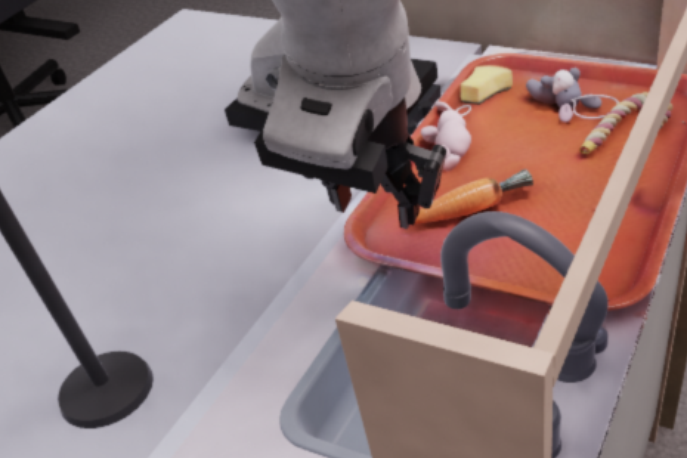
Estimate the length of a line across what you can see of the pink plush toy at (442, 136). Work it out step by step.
Physical size ≈ 5.3 cm
Edges: (422, 136), (470, 136)
Apparent size = 470 - 422 = 48 px
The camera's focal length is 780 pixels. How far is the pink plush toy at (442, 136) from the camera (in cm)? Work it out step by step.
Depth = focal length · physical size / apparent size = 780 · 5.3 / 48 = 86.1 cm
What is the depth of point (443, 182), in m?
0.832
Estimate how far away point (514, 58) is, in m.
0.990
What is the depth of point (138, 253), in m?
0.811
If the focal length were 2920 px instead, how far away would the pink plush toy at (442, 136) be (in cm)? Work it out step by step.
Depth = focal length · physical size / apparent size = 2920 · 5.3 / 48 = 322.4 cm
